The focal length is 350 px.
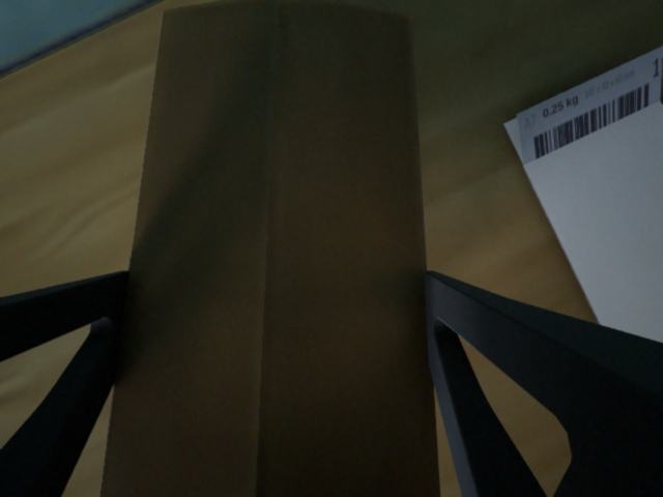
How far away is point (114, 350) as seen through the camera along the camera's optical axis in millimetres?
90

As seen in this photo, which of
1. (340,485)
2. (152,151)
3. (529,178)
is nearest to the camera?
(340,485)

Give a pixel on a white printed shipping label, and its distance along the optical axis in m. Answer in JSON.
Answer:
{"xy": [607, 88], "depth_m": 0.162}

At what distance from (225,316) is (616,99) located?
20.0 cm

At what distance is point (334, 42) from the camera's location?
10.9 centimetres

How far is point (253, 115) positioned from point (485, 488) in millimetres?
103

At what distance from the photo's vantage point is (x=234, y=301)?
0.280ft

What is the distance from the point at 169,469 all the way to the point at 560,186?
19.1 centimetres

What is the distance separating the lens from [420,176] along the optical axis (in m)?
0.11

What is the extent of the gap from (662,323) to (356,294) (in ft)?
0.57

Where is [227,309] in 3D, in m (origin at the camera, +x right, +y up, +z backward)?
(-0.026, -0.015, -0.086)

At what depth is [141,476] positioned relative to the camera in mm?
82

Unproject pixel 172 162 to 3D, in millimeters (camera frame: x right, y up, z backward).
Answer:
(-46, 25, -101)

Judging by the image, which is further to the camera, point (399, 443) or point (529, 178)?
point (529, 178)

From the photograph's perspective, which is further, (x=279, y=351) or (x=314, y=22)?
(x=314, y=22)

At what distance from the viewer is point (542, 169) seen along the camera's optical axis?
0.551ft

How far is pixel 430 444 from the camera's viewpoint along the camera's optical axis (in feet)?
0.29

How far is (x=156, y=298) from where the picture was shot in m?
0.09
